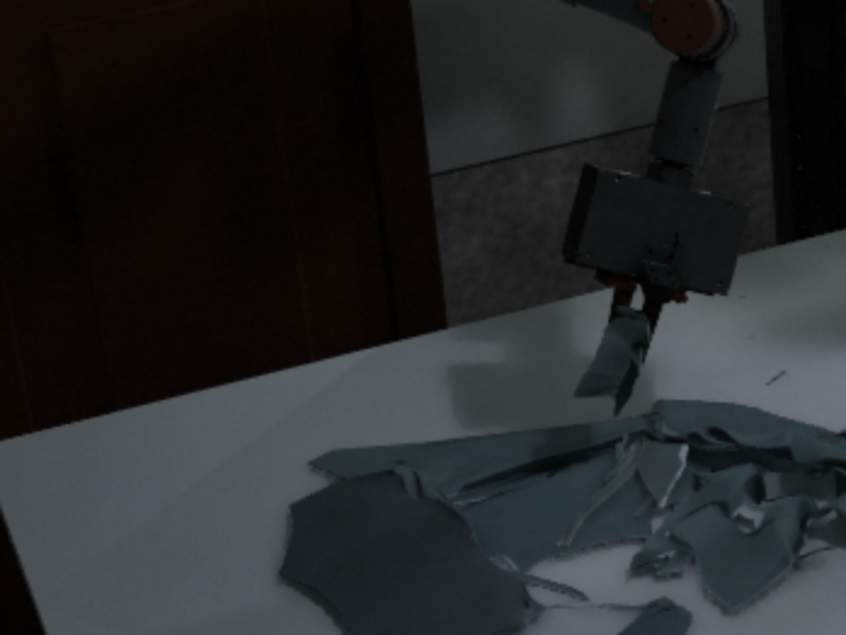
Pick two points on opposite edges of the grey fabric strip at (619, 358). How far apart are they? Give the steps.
Real span ~ 8.1 cm
Endpoints: (601, 396), (642, 312)
Apparent span = sqrt((642 - 601)**2 + (396 - 312)**2) = 93 px
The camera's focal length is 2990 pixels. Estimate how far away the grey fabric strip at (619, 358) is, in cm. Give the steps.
Distance = focal length * real span / apparent span = 2990 * 8.1 / 93 = 260.4 cm
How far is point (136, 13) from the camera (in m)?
3.652
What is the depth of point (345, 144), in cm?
384.8
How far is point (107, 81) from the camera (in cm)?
367.1
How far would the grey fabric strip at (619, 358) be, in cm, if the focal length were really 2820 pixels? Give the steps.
Distance = focal length * real span / apparent span = 2820 * 8.1 / 93 = 245.6 cm
